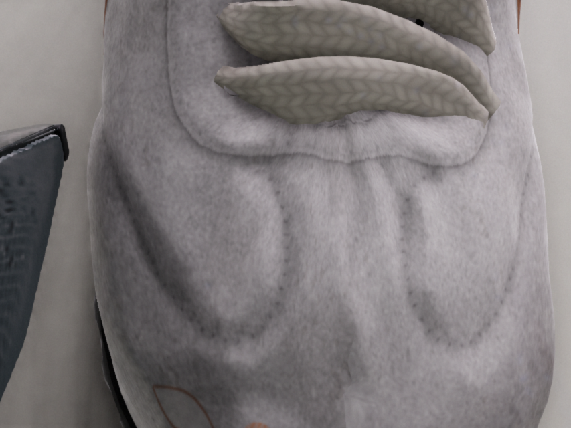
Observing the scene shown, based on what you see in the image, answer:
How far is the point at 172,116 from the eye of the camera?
9.6cm

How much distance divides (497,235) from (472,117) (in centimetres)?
1.7

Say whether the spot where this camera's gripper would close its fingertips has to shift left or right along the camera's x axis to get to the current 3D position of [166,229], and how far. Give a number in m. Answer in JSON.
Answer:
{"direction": "left", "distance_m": 0.025}

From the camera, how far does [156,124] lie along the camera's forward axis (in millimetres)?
97

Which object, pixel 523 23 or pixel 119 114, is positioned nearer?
pixel 119 114

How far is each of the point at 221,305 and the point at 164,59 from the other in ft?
0.12

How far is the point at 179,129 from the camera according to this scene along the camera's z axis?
0.10 metres

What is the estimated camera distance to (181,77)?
96 mm

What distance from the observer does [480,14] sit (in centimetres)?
10.0

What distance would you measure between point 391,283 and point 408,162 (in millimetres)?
17

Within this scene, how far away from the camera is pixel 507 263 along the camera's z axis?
98mm

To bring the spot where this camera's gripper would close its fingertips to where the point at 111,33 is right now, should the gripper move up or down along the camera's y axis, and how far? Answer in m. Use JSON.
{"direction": "up", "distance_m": 0.018}

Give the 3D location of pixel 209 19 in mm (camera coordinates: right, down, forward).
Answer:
(-11, -27, 97)

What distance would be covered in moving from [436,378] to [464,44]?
0.158ft

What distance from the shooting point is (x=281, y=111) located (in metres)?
0.09

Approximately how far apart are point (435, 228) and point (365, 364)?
20 millimetres

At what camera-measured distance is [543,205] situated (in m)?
0.11

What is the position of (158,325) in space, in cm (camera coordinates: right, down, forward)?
(-1.7, 1.5, 9.3)

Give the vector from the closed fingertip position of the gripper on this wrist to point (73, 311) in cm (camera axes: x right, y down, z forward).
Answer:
(-4.7, 2.7, 2.2)

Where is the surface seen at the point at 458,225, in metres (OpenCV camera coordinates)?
(0.023, 0.001, 0.094)

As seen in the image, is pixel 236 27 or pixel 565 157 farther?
pixel 565 157

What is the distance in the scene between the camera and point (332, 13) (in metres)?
0.09

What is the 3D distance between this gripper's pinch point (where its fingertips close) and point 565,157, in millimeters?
63
